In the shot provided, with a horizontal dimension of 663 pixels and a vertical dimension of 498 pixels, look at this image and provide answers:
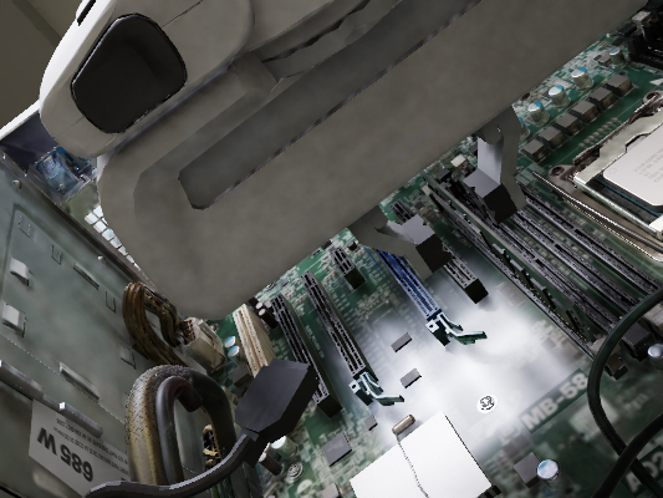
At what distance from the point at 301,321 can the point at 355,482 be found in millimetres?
115

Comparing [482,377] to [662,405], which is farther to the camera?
[482,377]

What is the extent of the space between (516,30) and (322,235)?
0.093 m

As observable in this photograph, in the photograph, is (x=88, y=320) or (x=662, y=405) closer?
(x=662, y=405)

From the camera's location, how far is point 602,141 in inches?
12.89

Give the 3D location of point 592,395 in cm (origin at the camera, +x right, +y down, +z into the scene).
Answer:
(7.1, 4.0, 19.6)

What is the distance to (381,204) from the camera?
1.341 ft

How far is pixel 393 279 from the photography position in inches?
14.07

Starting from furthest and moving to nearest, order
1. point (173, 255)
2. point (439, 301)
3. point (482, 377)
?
point (439, 301), point (482, 377), point (173, 255)

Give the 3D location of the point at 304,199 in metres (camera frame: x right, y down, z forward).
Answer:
(-0.009, -0.016, 0.239)

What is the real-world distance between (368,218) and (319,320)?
0.123 metres

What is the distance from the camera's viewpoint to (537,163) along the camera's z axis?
1.161ft

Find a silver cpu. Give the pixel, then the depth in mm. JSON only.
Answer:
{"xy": [651, 168], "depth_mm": 297}

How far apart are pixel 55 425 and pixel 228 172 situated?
101 millimetres

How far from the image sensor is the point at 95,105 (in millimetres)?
192

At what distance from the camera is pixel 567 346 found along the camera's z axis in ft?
0.890

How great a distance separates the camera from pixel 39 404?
0.236 m

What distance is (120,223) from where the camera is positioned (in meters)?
0.219

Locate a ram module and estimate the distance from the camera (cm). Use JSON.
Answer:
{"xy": [513, 265], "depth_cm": 28.3}
